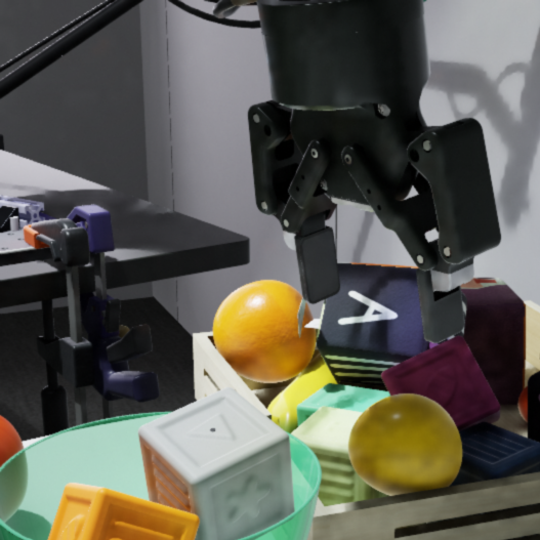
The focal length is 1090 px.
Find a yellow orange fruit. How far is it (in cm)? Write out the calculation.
Pixel: (383, 452)
Edge pixels: (348, 452), (459, 434)
Apparent size = √((459 − 348)² + (452 − 434)²) = 112 px
True size ≈ 5.9 cm
Depth = focal length × true size ÷ apparent size = 1090 × 5.9 ÷ 112 = 57.4 cm
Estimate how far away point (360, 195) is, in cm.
51.6
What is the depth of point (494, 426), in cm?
64.3
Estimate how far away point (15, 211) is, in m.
1.06
